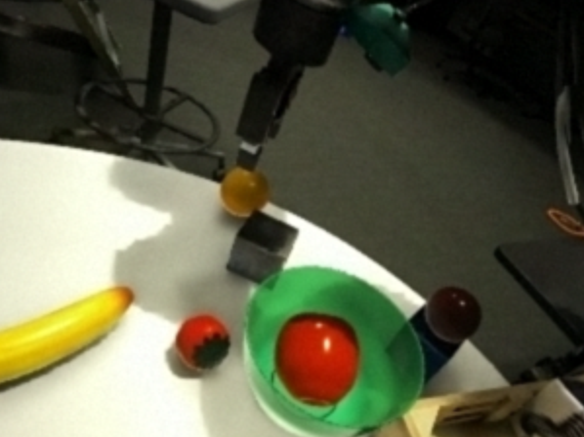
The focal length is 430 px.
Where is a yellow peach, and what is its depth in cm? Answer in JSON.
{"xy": [247, 186], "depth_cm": 50.4}
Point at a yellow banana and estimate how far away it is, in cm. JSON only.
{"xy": [38, 352], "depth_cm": 30.6}
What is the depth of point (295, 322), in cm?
36.1
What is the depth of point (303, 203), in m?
1.93
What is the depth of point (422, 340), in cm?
42.8
